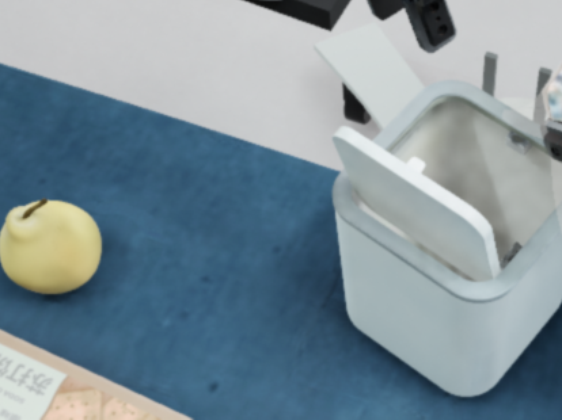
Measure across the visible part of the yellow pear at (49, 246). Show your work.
Physical span: about 6.7 cm
Edge pixels: (40, 292), (58, 201)
Span in the image = sqrt((58 - 40)^2 + (292 - 201)^2) = 93 px
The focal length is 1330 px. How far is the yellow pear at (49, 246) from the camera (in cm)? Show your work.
Depth = focal length * physical span / span in the image = 1330 * 6.7 / 93 = 95.8 cm
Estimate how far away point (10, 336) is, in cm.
93.6
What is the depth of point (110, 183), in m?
1.059
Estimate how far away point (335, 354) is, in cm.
97.0
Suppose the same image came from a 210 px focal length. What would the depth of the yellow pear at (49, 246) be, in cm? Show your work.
Depth = focal length * physical span / span in the image = 210 * 6.7 / 93 = 15.1 cm
